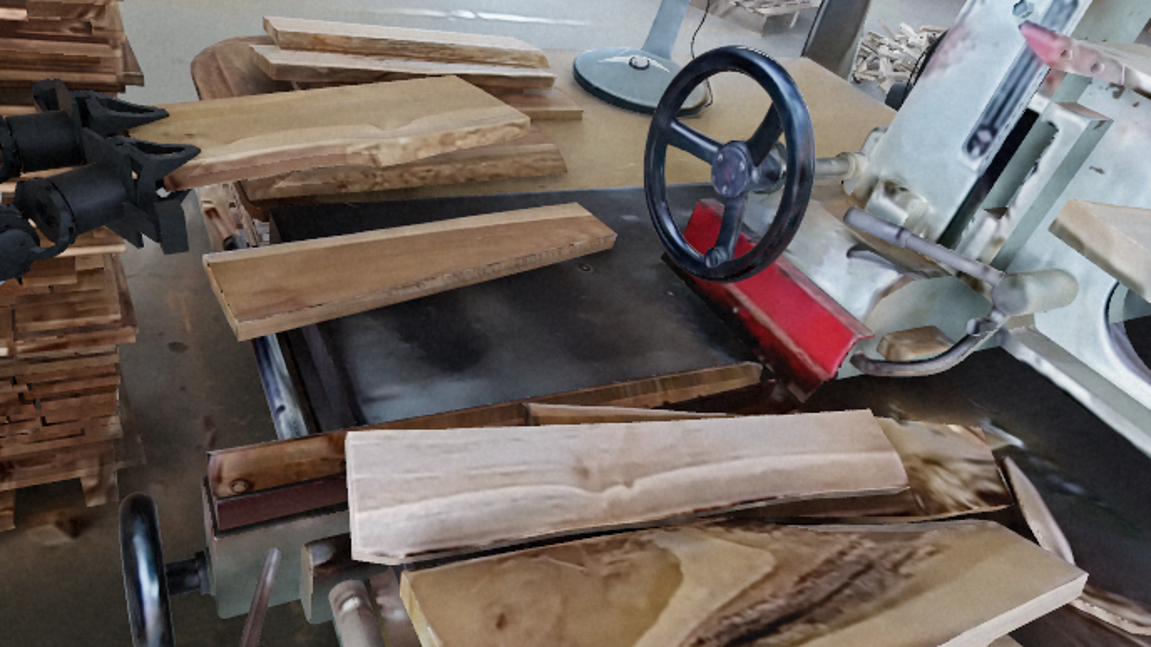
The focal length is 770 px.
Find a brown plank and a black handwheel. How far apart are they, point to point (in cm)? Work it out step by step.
Brown plank: pixel (454, 254), depth ≈ 85.6 cm
Black handwheel: pixel (767, 157), depth ≈ 74.7 cm
Offset in the image plane ≈ 32.1 cm
Depth offset = 85.6 − 74.7 = 10.9 cm
Total distance = √(offset in the image plane² + depth offset²) = √(32.1² + 10.9²) = 33.9 cm
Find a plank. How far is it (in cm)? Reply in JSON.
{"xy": [298, 136], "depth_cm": 86.4}
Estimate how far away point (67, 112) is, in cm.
78.2
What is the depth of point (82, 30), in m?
1.029
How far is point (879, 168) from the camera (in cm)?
79.9
